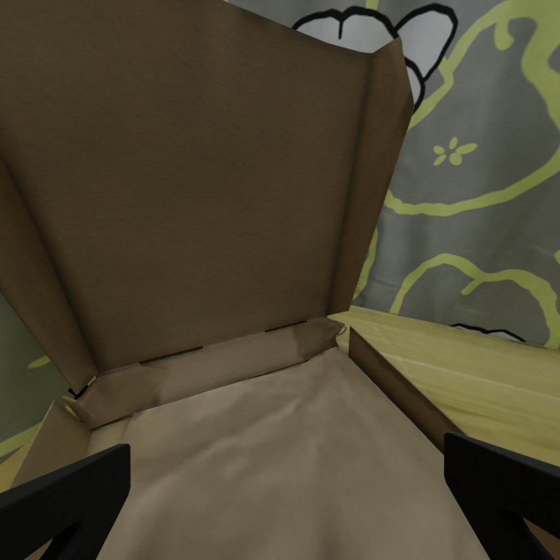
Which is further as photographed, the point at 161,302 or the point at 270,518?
the point at 161,302

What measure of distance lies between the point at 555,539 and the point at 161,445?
0.774 feet

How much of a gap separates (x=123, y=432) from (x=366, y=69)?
330 millimetres

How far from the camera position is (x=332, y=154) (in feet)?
0.57

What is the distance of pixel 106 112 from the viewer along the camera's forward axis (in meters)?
0.11

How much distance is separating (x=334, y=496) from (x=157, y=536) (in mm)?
106

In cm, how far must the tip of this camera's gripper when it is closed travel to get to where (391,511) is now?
14.0

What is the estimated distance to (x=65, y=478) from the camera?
0.04 meters

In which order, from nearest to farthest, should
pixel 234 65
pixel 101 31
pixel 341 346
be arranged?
pixel 101 31 → pixel 234 65 → pixel 341 346

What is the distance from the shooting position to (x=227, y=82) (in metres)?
0.13

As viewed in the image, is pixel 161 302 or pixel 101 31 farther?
pixel 161 302

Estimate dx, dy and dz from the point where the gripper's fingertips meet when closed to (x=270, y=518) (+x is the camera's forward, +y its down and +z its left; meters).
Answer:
(0.068, 0.092, 0.008)

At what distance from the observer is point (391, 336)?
290mm

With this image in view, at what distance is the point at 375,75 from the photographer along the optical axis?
15.7cm

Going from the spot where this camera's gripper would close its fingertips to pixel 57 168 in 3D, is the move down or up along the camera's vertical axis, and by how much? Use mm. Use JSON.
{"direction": "up", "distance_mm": 111}

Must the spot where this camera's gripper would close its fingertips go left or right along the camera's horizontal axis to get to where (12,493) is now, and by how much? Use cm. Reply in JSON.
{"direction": "left", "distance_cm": 4.8}

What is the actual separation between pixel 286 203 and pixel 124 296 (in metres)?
0.14

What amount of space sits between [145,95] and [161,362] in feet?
0.63

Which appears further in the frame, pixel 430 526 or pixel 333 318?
pixel 333 318

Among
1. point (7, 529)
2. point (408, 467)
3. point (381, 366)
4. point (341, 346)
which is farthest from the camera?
point (341, 346)

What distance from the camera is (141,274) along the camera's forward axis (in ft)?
0.51

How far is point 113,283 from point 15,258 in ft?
0.15

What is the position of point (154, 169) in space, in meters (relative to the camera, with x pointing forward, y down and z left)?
(0.131, -0.068, 0.077)

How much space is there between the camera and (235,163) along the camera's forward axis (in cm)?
14.8

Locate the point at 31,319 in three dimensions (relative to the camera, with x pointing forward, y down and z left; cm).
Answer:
(11.7, 2.1, 13.6)

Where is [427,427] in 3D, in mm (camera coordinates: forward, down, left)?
(170, 117, -118)

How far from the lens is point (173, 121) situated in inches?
4.92
